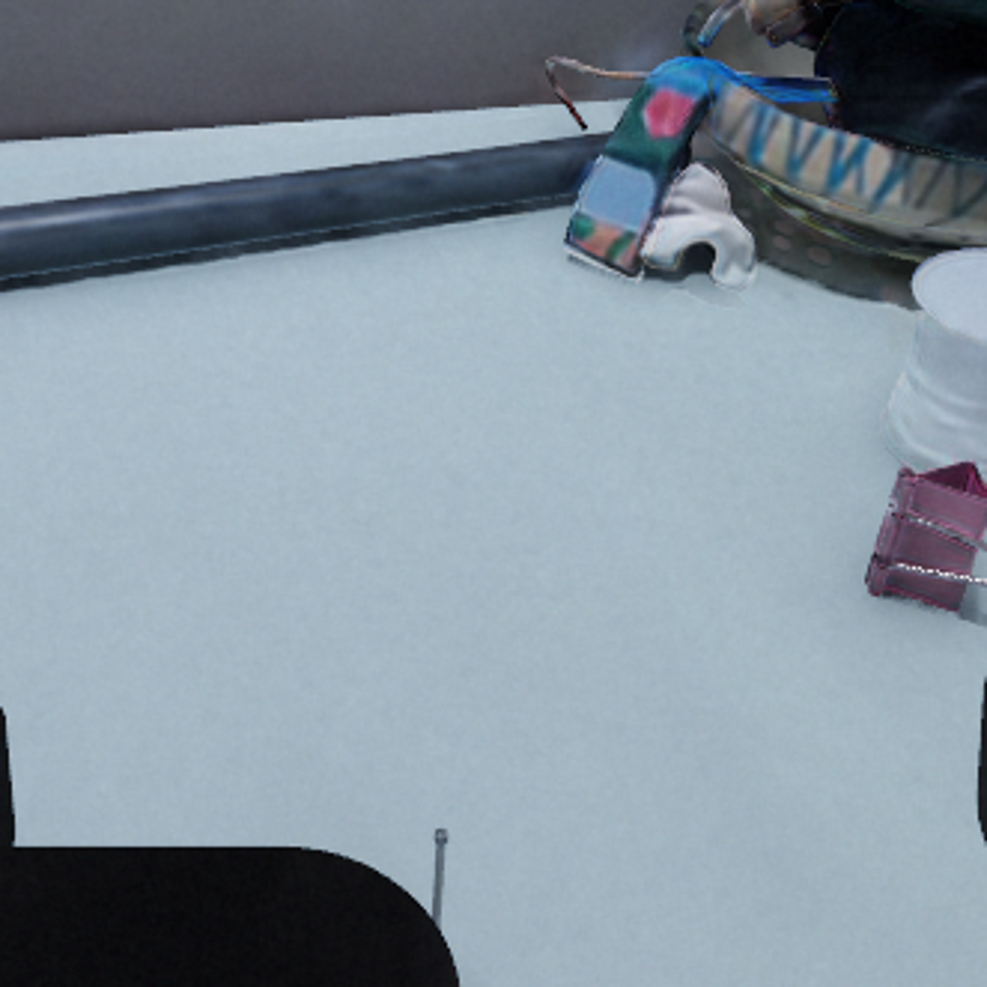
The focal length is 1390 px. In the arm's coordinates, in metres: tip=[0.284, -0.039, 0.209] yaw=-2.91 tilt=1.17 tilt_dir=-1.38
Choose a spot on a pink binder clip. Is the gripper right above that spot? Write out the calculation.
Pink binder clip: pixel (931, 529)
Going straight down, the gripper lands: below the picture
Gap right in the picture ≈ 0.093 m
Gap up in the picture ≈ 0.152 m
Picture right, in the arm's axes = (cos(yaw), sin(yaw)) = (cos(-2.91), sin(-2.91)) = (-0.973, -0.230)
Picture up, in the arm's axes = (-sin(yaw), cos(yaw)) = (0.230, -0.973)
Move = gap right * picture right + gap up * picture up = 0.093 * (-0.973, -0.230) + 0.152 * (0.230, -0.973) = (-0.056, -0.169) m
New position = tip + move = (0.284, -0.039) + (-0.056, -0.169) = (0.228, -0.208) m
Distance to move = sqrt((-0.056)^2 + (-0.169)^2) = 0.178 m
Lined up (within 0.02 m)? 0.178 >= 0.02, so no
